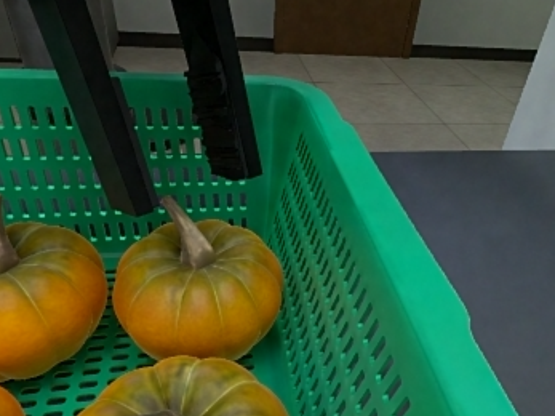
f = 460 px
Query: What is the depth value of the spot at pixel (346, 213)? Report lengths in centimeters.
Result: Depth: 17.3 cm.
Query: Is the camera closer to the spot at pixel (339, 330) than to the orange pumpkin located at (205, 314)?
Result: yes
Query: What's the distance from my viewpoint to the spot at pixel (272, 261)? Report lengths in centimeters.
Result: The depth is 22.2 cm.
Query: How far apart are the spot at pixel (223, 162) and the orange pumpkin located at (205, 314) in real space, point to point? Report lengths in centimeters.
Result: Just about 6.5 cm.
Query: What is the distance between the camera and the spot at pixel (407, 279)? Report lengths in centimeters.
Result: Roughly 13.1 cm from the viewpoint.
